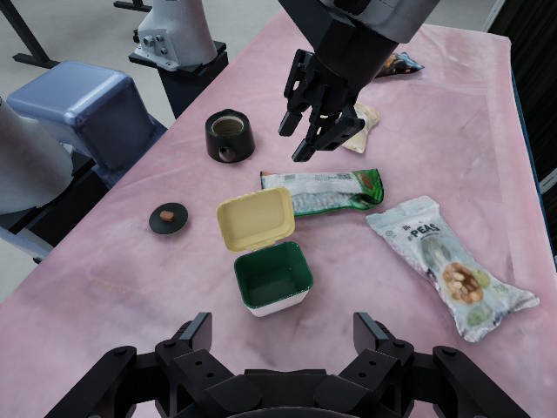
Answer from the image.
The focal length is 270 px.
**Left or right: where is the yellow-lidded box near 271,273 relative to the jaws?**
left

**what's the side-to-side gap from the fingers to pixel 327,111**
right 5.3 centimeters

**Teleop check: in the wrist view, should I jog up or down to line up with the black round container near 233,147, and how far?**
up 18.3 centimeters

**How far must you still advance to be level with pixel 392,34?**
approximately 6.4 centimeters

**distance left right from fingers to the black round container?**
left 8.3 centimeters

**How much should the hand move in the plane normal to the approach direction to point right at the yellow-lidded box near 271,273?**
left 1.3 centimeters and down 1.9 centimeters

